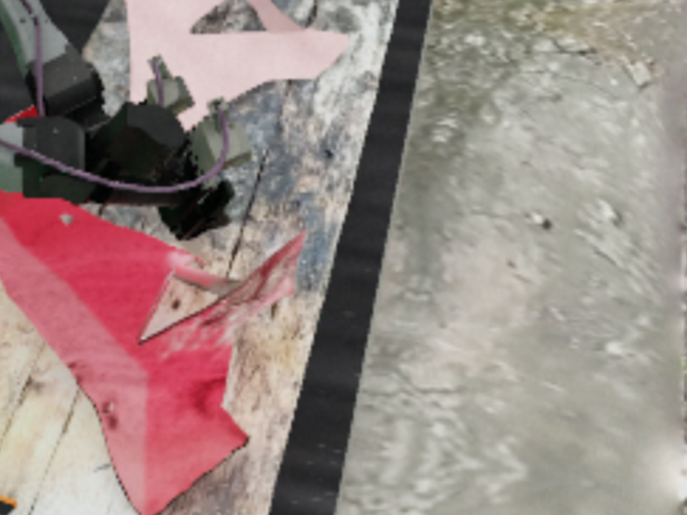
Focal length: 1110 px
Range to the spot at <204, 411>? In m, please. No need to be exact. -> 1.3 m
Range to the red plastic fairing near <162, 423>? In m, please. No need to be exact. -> 1.3 m
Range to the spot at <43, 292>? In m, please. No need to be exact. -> 1.4 m
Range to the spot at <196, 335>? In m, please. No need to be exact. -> 1.3 m
